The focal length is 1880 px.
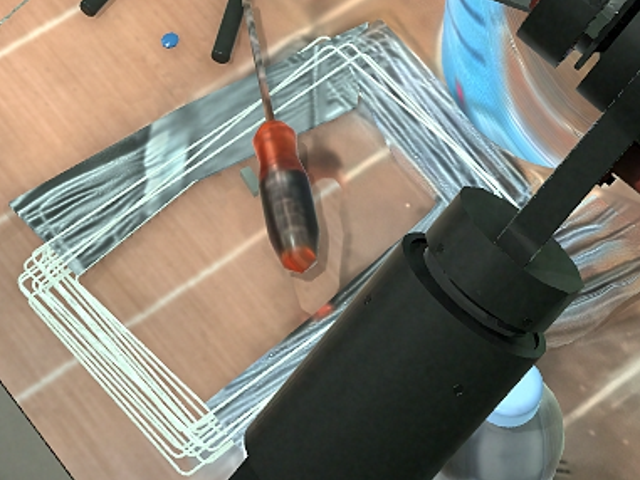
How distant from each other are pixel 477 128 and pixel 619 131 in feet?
2.34

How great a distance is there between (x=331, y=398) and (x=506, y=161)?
26.81 inches

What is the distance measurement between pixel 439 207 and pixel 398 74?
107 mm

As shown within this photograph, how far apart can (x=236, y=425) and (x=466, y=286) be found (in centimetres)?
59.8

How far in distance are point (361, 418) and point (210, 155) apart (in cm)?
66.7

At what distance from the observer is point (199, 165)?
4.110 feet

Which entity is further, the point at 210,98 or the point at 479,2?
the point at 210,98

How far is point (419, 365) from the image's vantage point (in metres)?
0.59

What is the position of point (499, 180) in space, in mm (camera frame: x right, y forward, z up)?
(121, 1264, 40)

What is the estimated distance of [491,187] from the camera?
125.9 centimetres

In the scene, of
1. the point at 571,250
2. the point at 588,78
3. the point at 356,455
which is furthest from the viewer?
the point at 571,250

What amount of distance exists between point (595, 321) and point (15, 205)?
386 mm

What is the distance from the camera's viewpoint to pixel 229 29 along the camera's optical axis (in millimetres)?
1303

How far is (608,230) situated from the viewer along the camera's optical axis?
4.118 feet

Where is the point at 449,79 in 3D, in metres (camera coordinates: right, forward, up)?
(0.088, 1.289, 0.110)

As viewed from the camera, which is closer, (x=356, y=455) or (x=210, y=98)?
(x=356, y=455)

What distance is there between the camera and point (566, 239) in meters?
1.25

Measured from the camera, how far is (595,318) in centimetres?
121.8

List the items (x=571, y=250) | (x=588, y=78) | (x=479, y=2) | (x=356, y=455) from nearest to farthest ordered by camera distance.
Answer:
(x=588, y=78), (x=356, y=455), (x=479, y=2), (x=571, y=250)

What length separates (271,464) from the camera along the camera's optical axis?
622mm

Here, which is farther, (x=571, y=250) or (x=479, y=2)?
(x=571, y=250)

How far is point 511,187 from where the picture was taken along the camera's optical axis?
1262mm

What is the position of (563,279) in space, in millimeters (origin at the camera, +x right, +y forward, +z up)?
(78, 601, -13)
